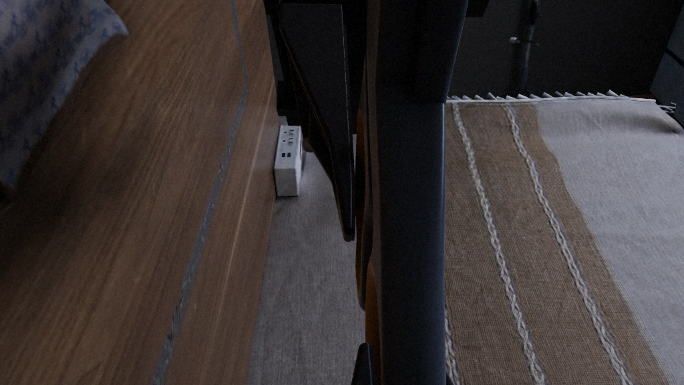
Input: Need the camera-distance difference: the surface at x=602, y=315 minus the surface at x=383, y=21. Reply in plain English.
Output: The camera's distance to the surface at x=602, y=315 is greater than its distance to the surface at x=383, y=21 by 576 millimetres.
Input: please estimate depth for the white box near x=291, y=175
Reply in plain English.
Output: The camera sees the white box near x=291, y=175 at a depth of 821 millimetres.
Input: More than 140 millimetres between the camera and the surface at x=100, y=148?
Output: Yes.
Input: For my depth test, please say which of the surface at x=540, y=257 and the surface at x=411, y=5 is the farther object. Reply in plain English.
Output: Depth comparison of the surface at x=540, y=257 and the surface at x=411, y=5: the farther is the surface at x=540, y=257.
Input: Tell me the distance from the camera to the surface at x=98, y=325. Reply in plain English.
Output: The surface at x=98, y=325 has a depth from the camera of 249 millimetres.
Input: Distance of the surface at x=640, y=281 from the lens? Reply in plain English.
Output: The photo places the surface at x=640, y=281 at a depth of 680 millimetres.
